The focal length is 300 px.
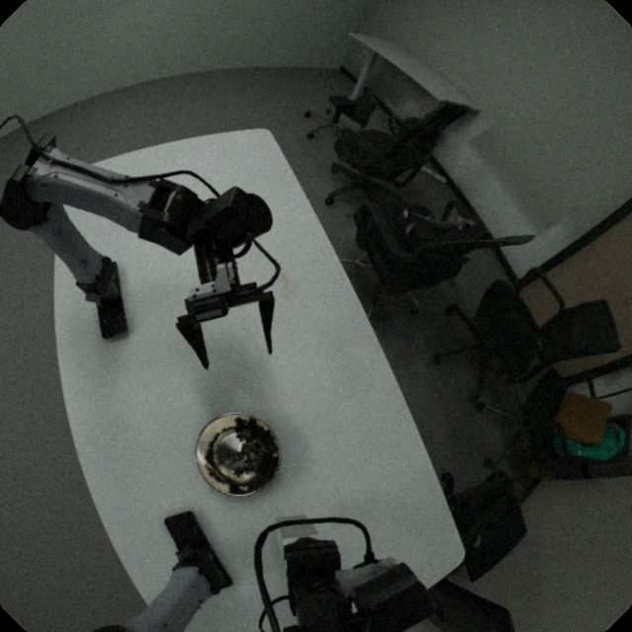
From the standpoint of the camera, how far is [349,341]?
0.73 metres

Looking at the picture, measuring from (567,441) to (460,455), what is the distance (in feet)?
2.14

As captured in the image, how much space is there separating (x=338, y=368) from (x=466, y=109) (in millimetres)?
1559

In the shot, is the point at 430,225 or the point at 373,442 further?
the point at 430,225

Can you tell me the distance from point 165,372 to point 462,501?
3.679 ft

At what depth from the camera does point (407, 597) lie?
167 mm

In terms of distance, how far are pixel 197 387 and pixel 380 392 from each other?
43.4cm

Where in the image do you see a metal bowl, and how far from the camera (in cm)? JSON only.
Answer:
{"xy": [220, 433], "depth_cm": 56.9}

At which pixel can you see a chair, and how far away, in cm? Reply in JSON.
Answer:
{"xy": [495, 506], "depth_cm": 79.5}

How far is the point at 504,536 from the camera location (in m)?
0.92

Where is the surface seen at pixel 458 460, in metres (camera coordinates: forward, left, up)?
(1.470, -0.848, -0.860)

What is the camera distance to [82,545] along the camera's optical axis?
0.81m

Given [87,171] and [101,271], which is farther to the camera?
[101,271]

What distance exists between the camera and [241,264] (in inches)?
29.08

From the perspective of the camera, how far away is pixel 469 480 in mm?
1436

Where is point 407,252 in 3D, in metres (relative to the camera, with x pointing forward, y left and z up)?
(1.367, -0.444, 0.310)

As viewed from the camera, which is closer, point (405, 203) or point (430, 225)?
point (430, 225)

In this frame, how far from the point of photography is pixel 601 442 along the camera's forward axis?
87.5 centimetres

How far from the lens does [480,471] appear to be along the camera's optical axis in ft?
4.83
